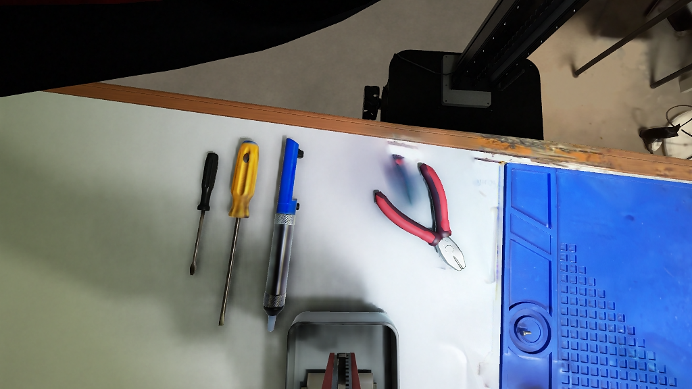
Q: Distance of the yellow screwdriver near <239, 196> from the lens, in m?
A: About 0.209 metres
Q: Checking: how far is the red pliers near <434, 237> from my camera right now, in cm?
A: About 21.0 centimetres
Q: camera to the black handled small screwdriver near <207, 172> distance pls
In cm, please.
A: About 22.0 centimetres
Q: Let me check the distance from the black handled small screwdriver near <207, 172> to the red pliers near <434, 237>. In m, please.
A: About 0.231 metres
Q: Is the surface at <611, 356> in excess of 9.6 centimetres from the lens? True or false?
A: True
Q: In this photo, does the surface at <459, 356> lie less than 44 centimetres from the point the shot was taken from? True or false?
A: True
